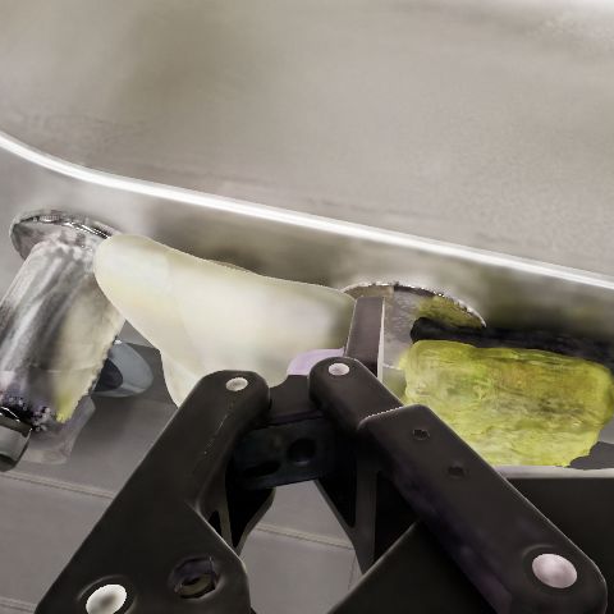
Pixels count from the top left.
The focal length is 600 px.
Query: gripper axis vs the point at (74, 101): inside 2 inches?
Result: No
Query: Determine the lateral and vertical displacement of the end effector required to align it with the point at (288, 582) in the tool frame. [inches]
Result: Left by 3.0 inches, down by 5.5 inches
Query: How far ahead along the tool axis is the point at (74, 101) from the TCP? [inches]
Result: Approx. 0.7 inches
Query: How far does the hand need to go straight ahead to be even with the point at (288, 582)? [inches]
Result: Approx. 1.3 inches
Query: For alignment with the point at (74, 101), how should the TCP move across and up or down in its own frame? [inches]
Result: Left by 4.7 inches, up by 2.2 inches
